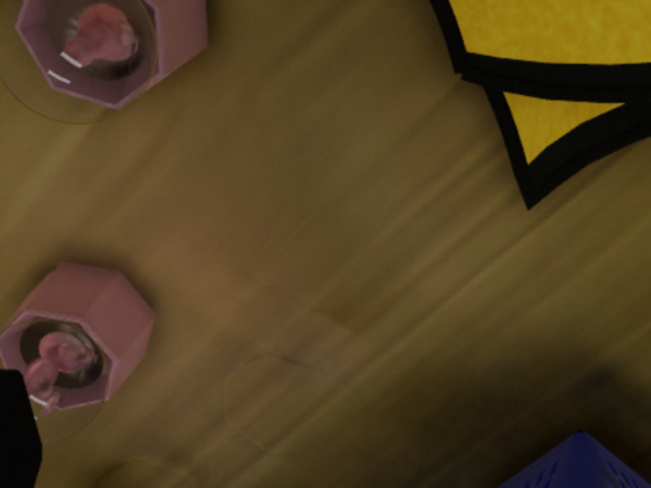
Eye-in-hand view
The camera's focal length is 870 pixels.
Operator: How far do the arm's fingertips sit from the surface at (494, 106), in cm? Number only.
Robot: 18.2
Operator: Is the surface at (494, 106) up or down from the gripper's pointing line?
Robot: down
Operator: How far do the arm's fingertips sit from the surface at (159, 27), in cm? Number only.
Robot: 17.6
